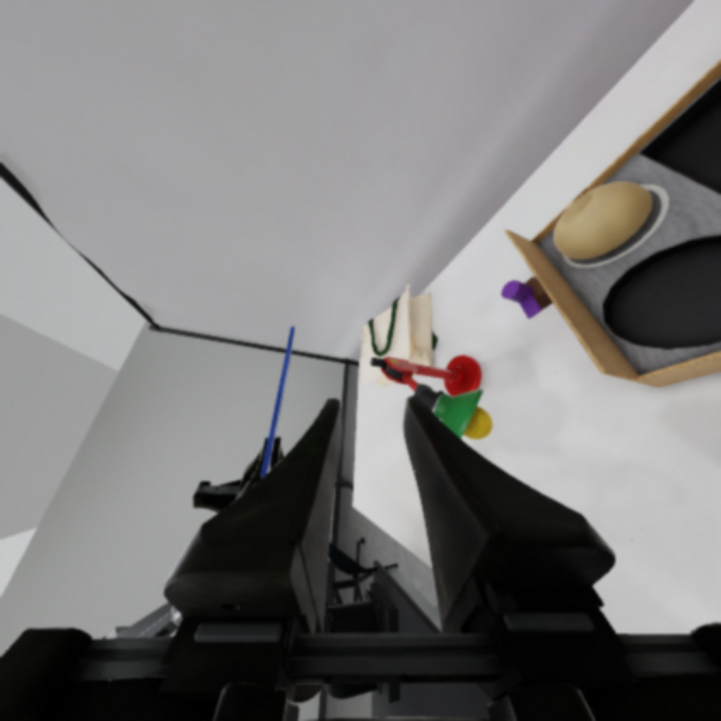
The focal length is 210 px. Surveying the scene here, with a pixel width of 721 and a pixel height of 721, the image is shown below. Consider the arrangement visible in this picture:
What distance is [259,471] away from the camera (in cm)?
22.9

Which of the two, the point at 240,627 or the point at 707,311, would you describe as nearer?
the point at 240,627

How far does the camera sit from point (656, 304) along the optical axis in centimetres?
19.8

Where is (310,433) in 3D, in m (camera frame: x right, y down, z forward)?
(-0.019, 0.027, 0.078)

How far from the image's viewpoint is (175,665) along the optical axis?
37 millimetres

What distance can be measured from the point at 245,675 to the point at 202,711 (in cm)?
1.1

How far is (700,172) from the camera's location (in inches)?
7.47

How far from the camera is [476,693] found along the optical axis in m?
0.23

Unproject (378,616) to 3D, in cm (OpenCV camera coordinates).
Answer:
(3.2, 45.8, 37.8)

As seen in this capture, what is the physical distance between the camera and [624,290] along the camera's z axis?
0.22 meters

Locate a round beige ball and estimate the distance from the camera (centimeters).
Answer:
(613, 207), 19.4 centimeters

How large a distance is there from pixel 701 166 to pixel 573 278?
111 mm

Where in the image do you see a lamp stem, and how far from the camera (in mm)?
(393,371), 335 mm

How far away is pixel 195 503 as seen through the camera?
9.30 inches

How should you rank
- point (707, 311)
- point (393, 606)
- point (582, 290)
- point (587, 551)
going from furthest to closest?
point (393, 606), point (582, 290), point (707, 311), point (587, 551)

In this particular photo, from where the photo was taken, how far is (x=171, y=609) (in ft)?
0.96

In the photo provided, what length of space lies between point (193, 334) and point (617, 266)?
62.05 inches

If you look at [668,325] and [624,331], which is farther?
[624,331]

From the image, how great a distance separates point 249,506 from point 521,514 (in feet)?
0.19
